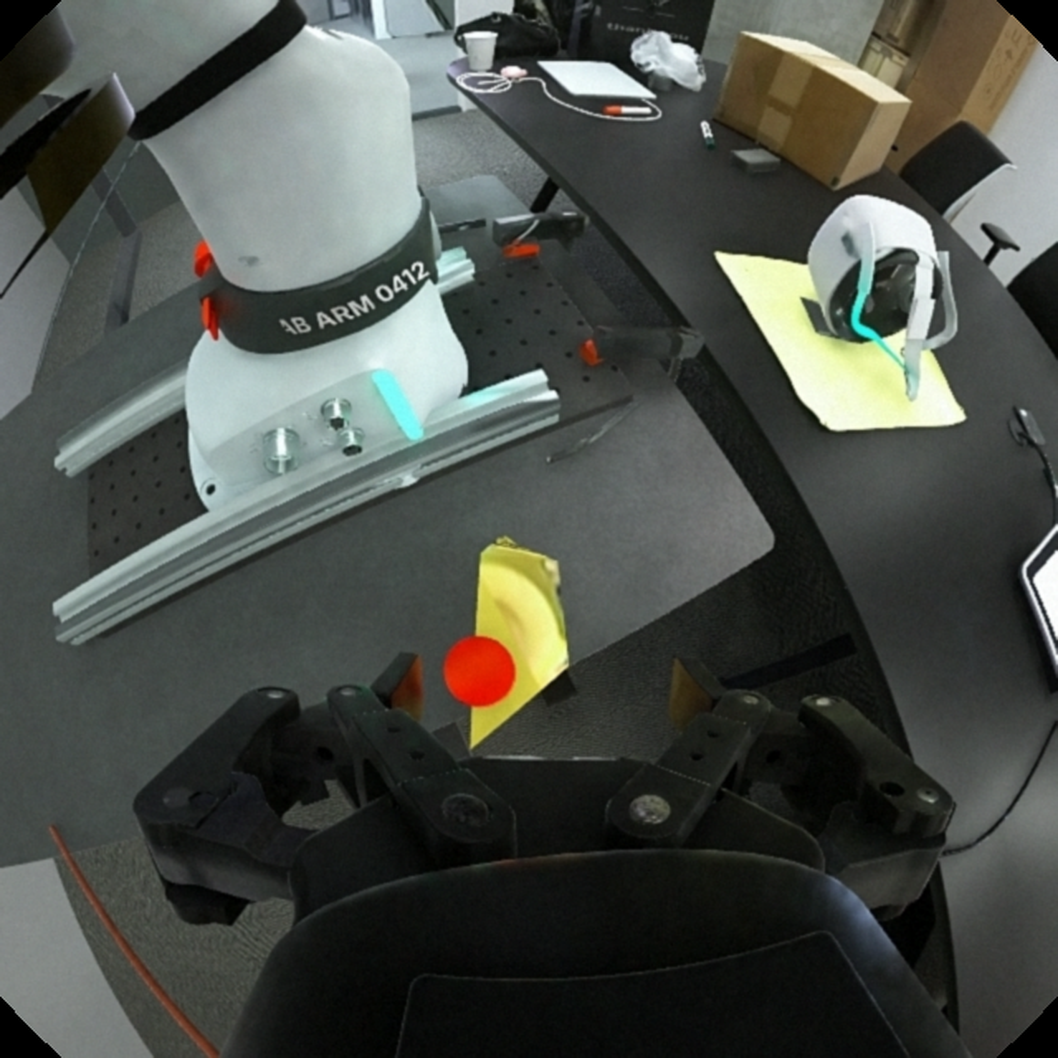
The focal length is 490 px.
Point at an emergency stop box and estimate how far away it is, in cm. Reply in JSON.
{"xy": [483, 670], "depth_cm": 20.7}
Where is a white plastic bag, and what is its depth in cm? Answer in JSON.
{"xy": [671, 70], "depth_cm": 82.2}
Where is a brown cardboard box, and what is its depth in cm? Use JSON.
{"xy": [781, 88], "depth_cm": 63.8}
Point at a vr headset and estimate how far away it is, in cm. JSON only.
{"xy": [855, 291], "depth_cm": 46.3}
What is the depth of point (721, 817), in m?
0.065
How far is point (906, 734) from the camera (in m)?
0.388
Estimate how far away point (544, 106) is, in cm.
78.3
